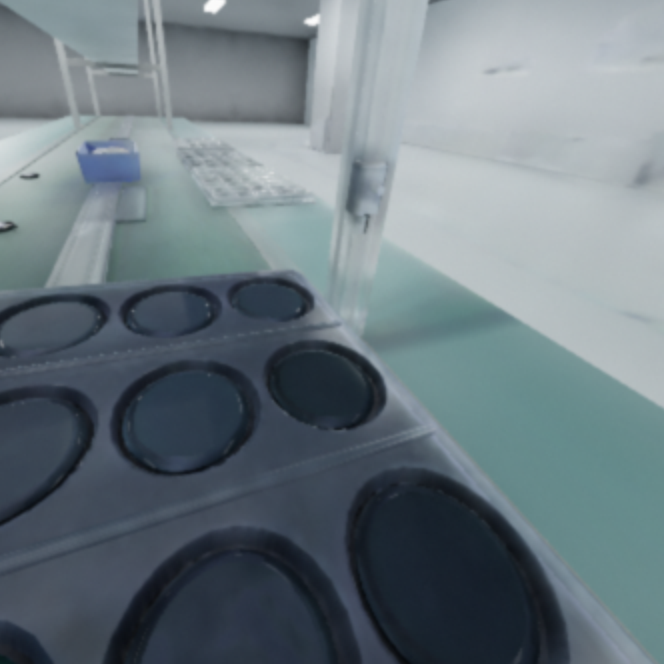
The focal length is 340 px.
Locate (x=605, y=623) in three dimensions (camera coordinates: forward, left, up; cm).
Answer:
(10.2, -5.9, -6.4)

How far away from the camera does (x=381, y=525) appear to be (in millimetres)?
108

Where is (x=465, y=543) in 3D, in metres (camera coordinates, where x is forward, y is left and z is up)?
(0.110, -0.032, -0.054)

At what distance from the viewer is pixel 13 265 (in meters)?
0.43

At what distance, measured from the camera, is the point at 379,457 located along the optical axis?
0.405 feet

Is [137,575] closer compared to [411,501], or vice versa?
[137,575]

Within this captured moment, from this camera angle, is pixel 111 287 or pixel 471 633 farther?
pixel 111 287

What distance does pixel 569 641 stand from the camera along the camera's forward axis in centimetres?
9.8

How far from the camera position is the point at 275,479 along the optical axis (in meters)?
0.11

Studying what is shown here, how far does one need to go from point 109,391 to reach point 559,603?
143mm

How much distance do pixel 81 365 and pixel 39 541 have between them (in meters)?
0.06

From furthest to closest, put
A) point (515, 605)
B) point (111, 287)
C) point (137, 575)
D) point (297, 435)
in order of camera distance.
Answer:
point (111, 287)
point (297, 435)
point (515, 605)
point (137, 575)

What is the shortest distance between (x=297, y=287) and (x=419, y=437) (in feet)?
0.38

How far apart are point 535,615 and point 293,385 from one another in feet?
0.29

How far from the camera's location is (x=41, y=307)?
145mm

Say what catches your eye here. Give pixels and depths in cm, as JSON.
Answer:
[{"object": "clear tray", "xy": [219, 185], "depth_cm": 82.8}, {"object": "black tray", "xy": [141, 535], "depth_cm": 8.7}]

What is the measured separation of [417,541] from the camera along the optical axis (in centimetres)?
10.7

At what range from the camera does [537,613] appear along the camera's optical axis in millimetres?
106
